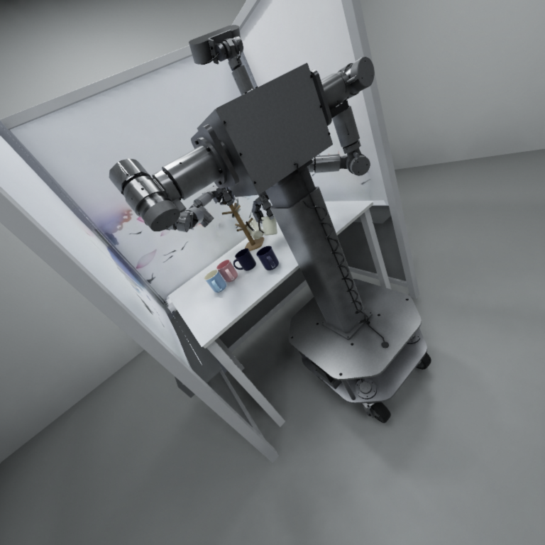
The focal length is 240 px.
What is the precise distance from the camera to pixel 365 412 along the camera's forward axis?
3.870ft

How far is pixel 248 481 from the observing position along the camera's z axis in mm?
1172

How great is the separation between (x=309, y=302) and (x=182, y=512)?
4.019 feet

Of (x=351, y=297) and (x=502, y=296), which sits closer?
(x=351, y=297)

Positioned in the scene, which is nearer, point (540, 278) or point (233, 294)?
point (233, 294)

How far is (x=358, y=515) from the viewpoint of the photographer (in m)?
0.916

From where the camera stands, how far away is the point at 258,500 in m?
1.094

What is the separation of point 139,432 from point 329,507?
142.0 cm

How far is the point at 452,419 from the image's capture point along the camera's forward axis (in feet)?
3.319

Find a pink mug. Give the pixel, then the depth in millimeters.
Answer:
(226, 268), 1208 millimeters

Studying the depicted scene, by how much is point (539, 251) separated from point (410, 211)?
1.095 metres

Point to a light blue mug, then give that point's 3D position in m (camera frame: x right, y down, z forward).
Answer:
[216, 282], at (-0.277, 0.051, 1.185)

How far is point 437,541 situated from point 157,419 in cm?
168.7

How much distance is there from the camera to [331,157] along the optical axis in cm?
107.1

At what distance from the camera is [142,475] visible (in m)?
1.454

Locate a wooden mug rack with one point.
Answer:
(255, 242)

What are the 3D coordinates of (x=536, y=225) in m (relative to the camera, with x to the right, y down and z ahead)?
(1.739, -0.311, 1.592)

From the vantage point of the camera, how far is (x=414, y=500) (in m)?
0.882

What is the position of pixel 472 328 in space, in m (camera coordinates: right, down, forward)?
(1.046, 0.292, 1.264)

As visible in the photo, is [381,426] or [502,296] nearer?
[381,426]
